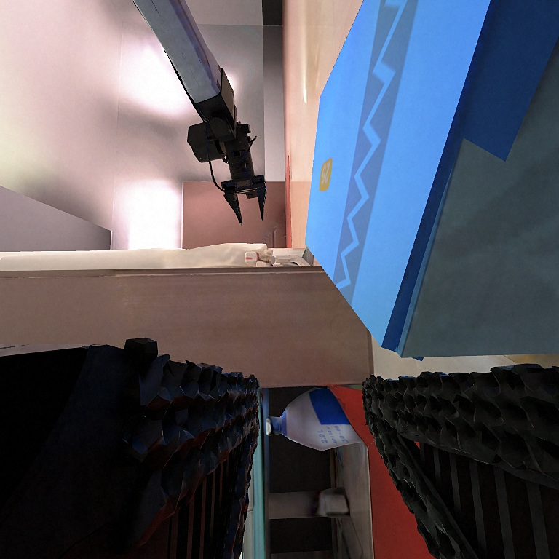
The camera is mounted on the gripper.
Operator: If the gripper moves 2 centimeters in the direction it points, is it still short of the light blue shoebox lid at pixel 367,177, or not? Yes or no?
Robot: yes
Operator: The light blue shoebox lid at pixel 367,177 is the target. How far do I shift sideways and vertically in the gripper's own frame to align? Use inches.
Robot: 2 inches right / 5 inches up
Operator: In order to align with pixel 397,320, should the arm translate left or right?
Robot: right
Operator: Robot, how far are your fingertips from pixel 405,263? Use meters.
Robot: 0.07 meters
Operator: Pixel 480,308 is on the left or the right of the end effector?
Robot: right
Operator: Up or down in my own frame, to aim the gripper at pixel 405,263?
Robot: up
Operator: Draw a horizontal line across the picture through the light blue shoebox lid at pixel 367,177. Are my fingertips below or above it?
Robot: below
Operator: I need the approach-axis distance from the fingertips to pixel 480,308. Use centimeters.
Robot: 2 centimeters
